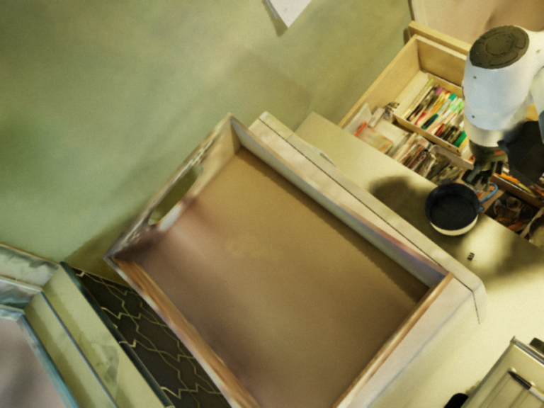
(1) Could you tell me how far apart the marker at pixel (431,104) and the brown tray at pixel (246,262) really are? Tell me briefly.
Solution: The distance is about 79 centimetres.
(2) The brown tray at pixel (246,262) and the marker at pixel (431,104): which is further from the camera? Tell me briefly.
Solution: My answer is the marker.
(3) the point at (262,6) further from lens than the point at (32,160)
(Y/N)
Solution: Y
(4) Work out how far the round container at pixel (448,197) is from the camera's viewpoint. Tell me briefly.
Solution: Maybe 108 centimetres.
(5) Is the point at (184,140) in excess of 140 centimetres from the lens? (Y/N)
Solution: N
